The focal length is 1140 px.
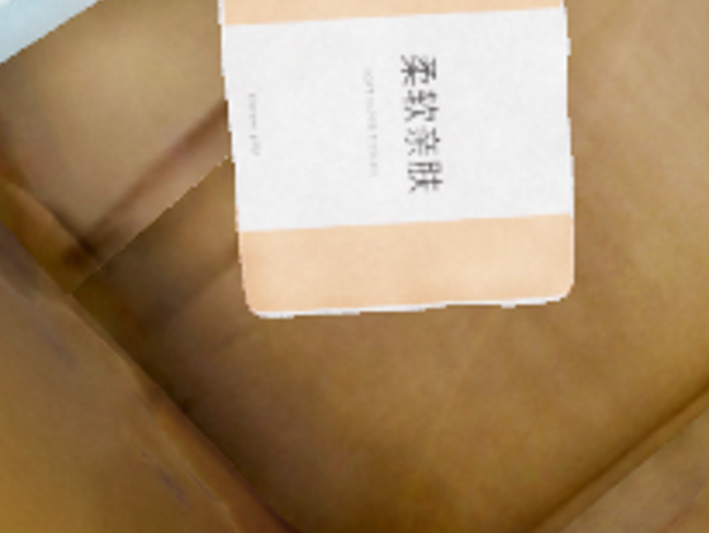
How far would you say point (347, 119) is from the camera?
0.291 m

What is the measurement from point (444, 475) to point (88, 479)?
11.7 cm

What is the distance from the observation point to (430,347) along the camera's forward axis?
34.2 cm

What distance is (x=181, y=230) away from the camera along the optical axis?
1.113 ft

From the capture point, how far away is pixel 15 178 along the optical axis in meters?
0.341

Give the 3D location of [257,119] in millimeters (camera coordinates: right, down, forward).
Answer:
(-24, -38, 294)

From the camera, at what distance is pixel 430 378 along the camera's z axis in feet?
1.128

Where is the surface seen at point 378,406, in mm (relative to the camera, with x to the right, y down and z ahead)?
(8, 42, 346)

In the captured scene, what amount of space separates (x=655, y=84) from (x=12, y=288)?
0.187m

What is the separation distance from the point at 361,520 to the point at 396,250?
0.102 meters

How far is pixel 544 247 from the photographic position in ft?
0.956

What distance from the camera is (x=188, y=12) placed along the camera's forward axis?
32.9 centimetres

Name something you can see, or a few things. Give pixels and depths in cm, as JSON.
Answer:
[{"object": "orange white tissue pack", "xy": [402, 12], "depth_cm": 28.6}]

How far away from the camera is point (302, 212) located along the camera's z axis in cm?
29.6

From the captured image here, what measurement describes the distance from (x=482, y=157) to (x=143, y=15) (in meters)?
0.110
